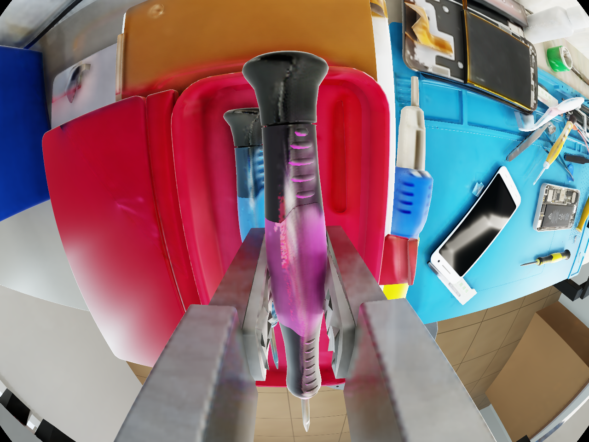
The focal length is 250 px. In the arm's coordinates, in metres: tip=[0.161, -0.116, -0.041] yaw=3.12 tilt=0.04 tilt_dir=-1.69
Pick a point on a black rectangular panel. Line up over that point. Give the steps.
Black rectangular panel: pixel (504, 79)
Spot straight below the gripper: (295, 217)
Offset right in the picture ≈ 0.179 m
Offset up in the picture ≈ 0.097 m
Picture right, in the arm's axes = (cos(yaw), sin(yaw)) = (cos(3.12), sin(3.12)) = (-1.000, 0.022)
Picture up, in the arm's axes = (-sin(yaw), cos(yaw)) = (-0.022, -1.000)
Move = offset right × picture right + offset up × picture up = 0.179 × (-1.000, 0.022) + 0.097 × (-0.022, -1.000) = (-0.181, -0.093) m
Goal = tip + move = (0.161, -0.116) + (-0.181, -0.093) = (-0.020, -0.209) m
Length of the move = √((-0.181)² + (-0.093)²) = 0.203 m
Lined up already (within 0.02 m)? 0.203 ≥ 0.02, so no
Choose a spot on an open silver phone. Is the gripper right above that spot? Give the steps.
Open silver phone: pixel (559, 209)
Spot straight below the gripper: (295, 217)
Offset right in the picture ≈ 0.349 m
Offset up in the picture ≈ -0.025 m (measured parallel to the ground, though from here the point appears above the landing spot)
Picture right, in the arm's axes = (cos(yaw), sin(yaw)) = (cos(3.12), sin(3.12)) = (-1.000, 0.022)
Picture up, in the arm's axes = (-sin(yaw), cos(yaw)) = (-0.022, -1.000)
Move = offset right × picture right + offset up × picture up = 0.349 × (-1.000, 0.022) + (-0.025) × (-0.022, -1.000) = (-0.348, 0.033) m
Goal = tip + move = (0.161, -0.116) + (-0.348, 0.033) = (-0.187, -0.083) m
Length of the move = √((-0.348)² + 0.033²) = 0.350 m
Lined up (within 0.02 m)? 0.350 ≥ 0.02, so no
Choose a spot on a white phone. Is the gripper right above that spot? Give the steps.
White phone: pixel (497, 214)
Spot straight below the gripper: (295, 217)
Offset right in the picture ≈ 0.205 m
Offset up in the picture ≈ -0.030 m
Picture right, in the arm's axes = (cos(yaw), sin(yaw)) = (cos(3.12), sin(3.12)) = (-1.000, 0.022)
Picture up, in the arm's axes = (-sin(yaw), cos(yaw)) = (-0.022, -1.000)
Move = offset right × picture right + offset up × picture up = 0.205 × (-1.000, 0.022) + (-0.030) × (-0.022, -1.000) = (-0.204, 0.035) m
Goal = tip + move = (0.161, -0.116) + (-0.204, 0.035) = (-0.043, -0.081) m
Length of the move = √((-0.204)² + 0.035²) = 0.207 m
Lined up (within 0.02 m)? 0.207 ≥ 0.02, so no
